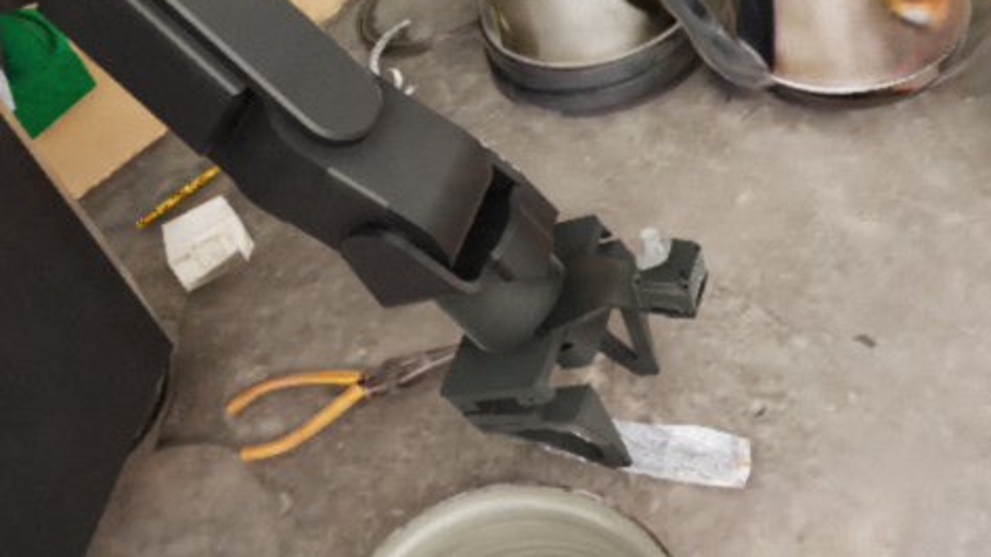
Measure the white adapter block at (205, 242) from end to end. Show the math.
Real size ~ 5.4 cm
Endpoints: (168, 261), (242, 224)
Size in the image = sqrt((242 - 168)**2 + (261 - 224)**2) = 83 px
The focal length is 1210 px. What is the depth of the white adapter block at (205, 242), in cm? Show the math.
Distance from the camera = focal length * real size / size in the image = 1210 * 5.4 / 83 = 78.7 cm
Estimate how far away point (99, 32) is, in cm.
52.6
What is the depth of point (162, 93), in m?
0.530
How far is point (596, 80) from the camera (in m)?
0.812
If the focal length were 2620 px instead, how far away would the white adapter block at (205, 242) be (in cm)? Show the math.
Distance from the camera = focal length * real size / size in the image = 2620 * 5.4 / 83 = 170.5 cm
